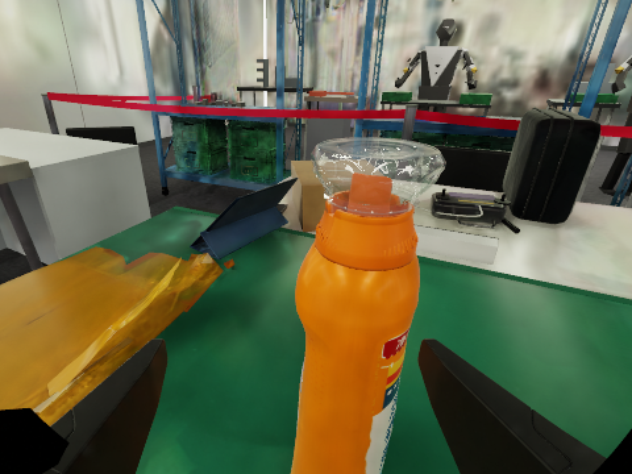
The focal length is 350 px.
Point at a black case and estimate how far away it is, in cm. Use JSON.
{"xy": [568, 137], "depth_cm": 78.3}
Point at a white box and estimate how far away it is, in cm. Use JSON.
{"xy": [474, 248], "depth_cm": 70.0}
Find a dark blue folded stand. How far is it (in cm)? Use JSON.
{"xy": [249, 210], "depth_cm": 75.5}
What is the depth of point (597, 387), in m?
0.411
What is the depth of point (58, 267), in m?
0.661
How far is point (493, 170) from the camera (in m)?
1.540
